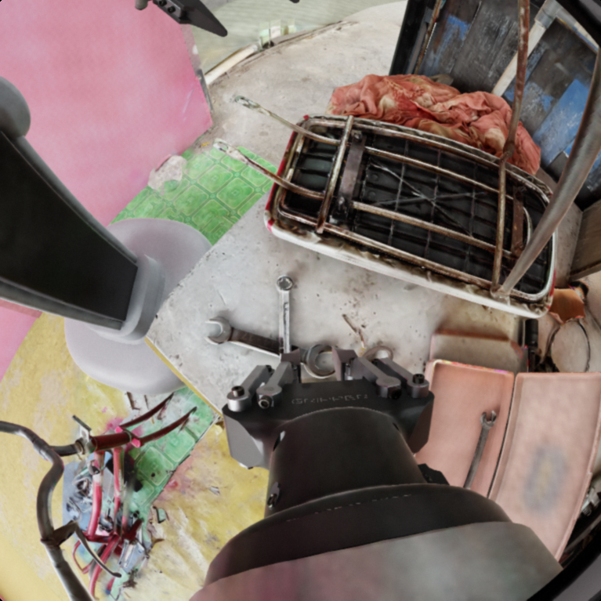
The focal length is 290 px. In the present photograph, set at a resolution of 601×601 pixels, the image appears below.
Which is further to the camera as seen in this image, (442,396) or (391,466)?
(442,396)

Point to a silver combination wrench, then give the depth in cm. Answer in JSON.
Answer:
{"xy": [284, 342], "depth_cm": 28.4}

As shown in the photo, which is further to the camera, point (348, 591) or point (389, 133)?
point (389, 133)

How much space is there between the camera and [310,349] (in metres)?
0.286

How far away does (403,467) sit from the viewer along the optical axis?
6.1 cm

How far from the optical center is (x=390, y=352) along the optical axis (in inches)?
11.24

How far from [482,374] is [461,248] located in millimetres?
145

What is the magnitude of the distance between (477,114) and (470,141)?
4.19 inches

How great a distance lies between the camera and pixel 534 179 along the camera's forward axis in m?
0.255

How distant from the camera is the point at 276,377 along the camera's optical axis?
5.24 inches

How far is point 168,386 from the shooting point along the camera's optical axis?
737 millimetres

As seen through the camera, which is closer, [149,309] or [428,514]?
[428,514]

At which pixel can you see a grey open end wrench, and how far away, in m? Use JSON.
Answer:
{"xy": [472, 474], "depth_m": 0.251}

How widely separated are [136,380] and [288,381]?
745mm

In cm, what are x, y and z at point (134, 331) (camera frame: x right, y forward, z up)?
(-42.9, 66.8, -7.9)

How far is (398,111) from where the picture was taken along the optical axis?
1.042 ft

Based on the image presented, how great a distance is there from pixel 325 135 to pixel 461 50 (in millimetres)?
437

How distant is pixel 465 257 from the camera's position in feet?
0.884

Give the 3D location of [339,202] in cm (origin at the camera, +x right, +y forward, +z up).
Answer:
(3.4, 24.2, 8.5)

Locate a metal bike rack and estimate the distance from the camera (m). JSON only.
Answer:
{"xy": [380, 190], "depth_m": 0.283}
